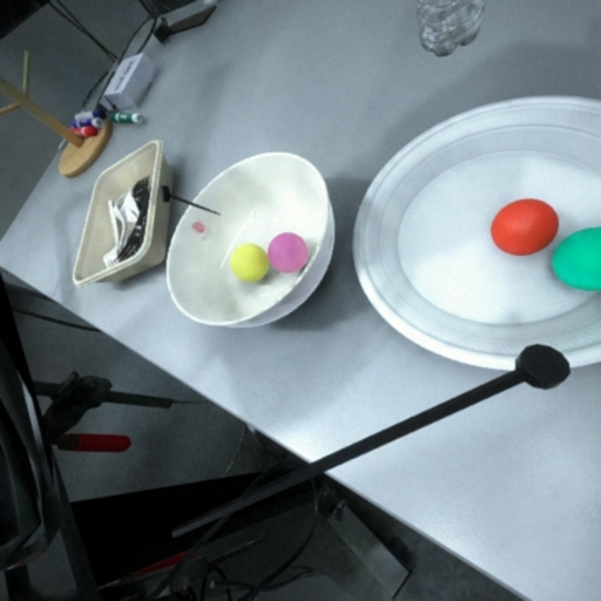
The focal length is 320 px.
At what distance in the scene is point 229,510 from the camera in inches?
2.48

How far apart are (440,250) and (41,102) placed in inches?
62.94

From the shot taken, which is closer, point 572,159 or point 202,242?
point 572,159

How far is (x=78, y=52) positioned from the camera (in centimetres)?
124.8

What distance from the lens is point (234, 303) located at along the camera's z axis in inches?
13.10

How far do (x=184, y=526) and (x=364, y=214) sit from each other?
269mm

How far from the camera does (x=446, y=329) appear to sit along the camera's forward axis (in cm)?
22.9

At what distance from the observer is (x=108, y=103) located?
0.708 m

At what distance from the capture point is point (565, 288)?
8.66 inches

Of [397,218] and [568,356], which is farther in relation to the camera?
[397,218]

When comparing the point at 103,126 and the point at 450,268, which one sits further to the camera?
the point at 103,126

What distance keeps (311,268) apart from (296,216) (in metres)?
0.119

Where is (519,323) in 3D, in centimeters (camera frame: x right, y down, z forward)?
(15.5, 1.6, 22.4)

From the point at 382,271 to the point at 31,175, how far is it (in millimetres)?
1532

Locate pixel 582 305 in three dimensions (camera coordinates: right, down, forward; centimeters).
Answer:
(18.7, 0.4, 21.1)

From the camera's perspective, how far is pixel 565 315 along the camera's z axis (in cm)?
21.3

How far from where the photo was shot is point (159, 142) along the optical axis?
47.6 centimetres
